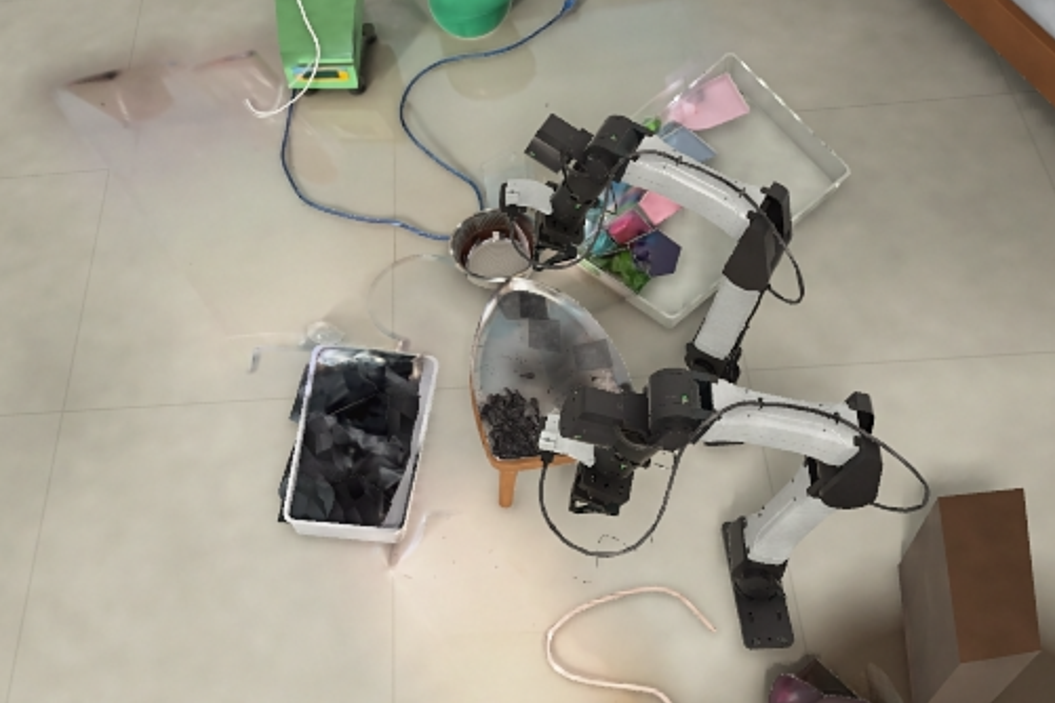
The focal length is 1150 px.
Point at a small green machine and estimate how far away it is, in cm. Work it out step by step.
Position in the image: (342, 7)
Endpoints: (276, 18), (363, 10)
Apparent size = √((363 − 276)² + (18 − 10)²) = 87 px
Real size ≈ 19.8 cm
Distance from the camera = focal length × real size / apparent size = 1150 × 19.8 / 87 = 261.7 cm
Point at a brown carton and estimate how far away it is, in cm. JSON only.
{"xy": [961, 621], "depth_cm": 144.4}
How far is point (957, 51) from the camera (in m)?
2.304
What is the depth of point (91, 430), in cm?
204.9
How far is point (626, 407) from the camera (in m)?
1.356
